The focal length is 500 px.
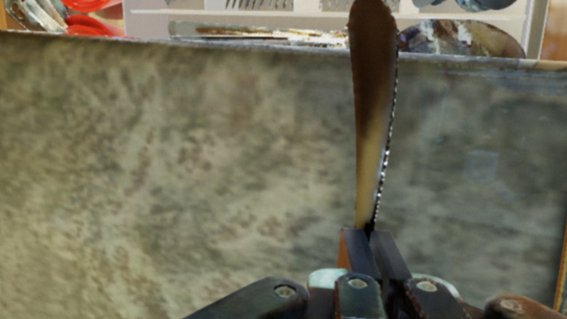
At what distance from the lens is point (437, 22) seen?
0.982 feet

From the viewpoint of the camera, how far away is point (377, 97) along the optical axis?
0.151 metres

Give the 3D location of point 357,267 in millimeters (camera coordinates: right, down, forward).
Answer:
(20, 30, 137)

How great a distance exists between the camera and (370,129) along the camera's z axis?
0.512 ft

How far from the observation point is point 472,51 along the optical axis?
29.4cm

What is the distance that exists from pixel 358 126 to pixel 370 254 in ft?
0.134

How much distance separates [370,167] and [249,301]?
6.6 centimetres

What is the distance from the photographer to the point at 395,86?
0.147 meters

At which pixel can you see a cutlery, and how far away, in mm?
[376, 108], 153 mm

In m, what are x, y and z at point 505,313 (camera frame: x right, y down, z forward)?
(0.050, 0.035, 0.113)

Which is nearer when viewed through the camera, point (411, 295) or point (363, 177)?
point (411, 295)

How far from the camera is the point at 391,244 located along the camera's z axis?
154mm

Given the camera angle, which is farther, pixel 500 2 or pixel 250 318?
pixel 500 2

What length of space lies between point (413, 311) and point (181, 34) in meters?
0.351

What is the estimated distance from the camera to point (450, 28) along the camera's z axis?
0.296 meters

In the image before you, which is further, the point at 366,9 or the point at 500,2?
the point at 500,2

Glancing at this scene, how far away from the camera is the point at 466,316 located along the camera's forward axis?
11.0 cm

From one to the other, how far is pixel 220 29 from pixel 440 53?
175 millimetres
